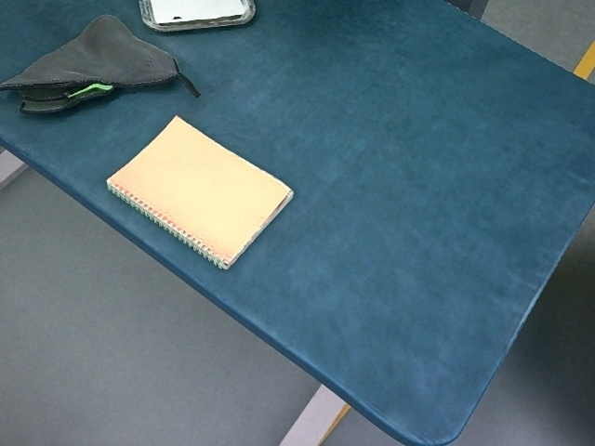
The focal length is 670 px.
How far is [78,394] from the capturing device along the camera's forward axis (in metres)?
1.523

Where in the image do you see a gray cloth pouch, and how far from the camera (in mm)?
(62, 78), 969 mm

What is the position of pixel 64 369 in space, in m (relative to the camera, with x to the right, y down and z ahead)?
(-0.537, 0.338, 1.550)

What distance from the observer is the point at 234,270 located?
2.904ft

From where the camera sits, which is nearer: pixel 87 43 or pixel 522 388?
pixel 87 43

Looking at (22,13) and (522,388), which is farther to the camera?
(522,388)

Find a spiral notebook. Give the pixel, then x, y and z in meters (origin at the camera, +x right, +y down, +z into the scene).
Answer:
(197, 170), at (-0.140, -0.074, 0.945)

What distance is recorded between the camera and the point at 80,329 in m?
1.604

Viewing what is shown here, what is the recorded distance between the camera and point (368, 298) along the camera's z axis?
2.900 feet

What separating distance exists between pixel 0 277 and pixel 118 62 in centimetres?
87.1

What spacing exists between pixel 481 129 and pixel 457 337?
362 millimetres

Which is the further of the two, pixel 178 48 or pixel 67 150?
pixel 178 48

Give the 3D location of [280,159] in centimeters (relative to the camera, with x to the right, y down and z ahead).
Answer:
(-2.5, -9.4, 98.8)

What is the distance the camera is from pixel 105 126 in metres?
0.986

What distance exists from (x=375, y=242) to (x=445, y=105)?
0.958 ft

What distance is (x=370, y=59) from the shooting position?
1.115 meters

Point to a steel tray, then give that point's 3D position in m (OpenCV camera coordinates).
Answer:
(177, 26), at (-0.195, -0.318, 1.089)

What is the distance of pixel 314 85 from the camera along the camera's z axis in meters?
1.073

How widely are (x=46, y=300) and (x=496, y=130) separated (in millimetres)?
1136

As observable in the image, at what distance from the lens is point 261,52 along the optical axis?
1098 mm
